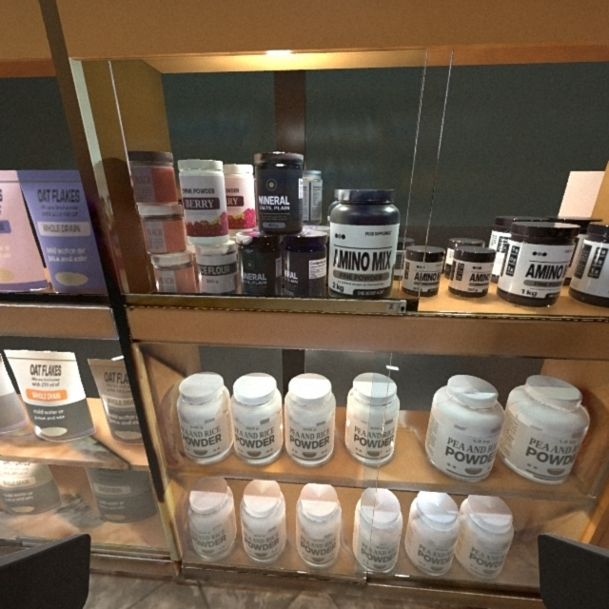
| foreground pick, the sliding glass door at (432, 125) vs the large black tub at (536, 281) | The sliding glass door. |
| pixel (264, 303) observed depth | 0.676 metres. |
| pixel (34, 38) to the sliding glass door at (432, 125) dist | 0.712 metres. |
